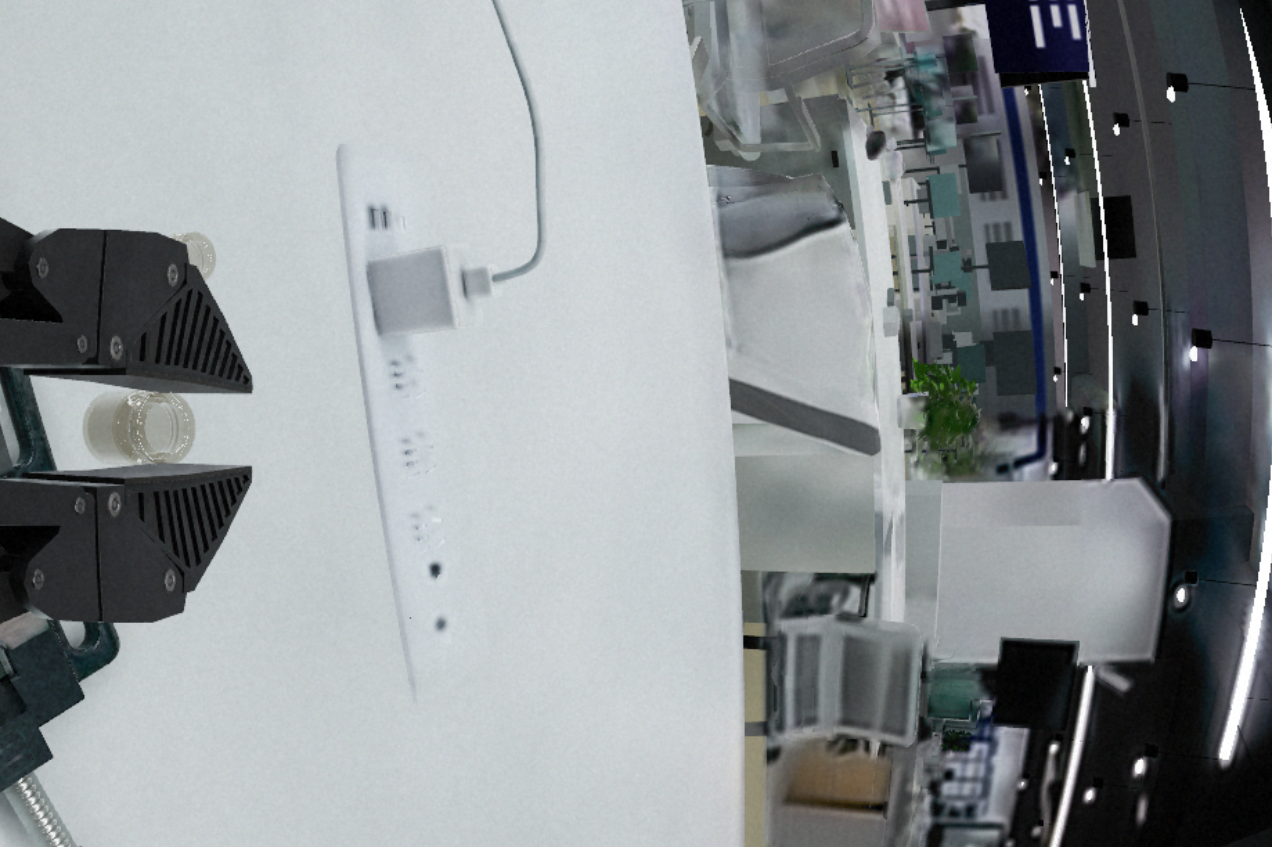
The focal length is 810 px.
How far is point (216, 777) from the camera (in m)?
0.30
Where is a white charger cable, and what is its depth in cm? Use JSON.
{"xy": [476, 288], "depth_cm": 38.3}
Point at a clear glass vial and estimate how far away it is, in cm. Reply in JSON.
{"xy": [154, 425], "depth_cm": 21.3}
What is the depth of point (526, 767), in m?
0.51
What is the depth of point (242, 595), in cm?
32.6
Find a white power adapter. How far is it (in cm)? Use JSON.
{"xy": [400, 303], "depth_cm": 39.7}
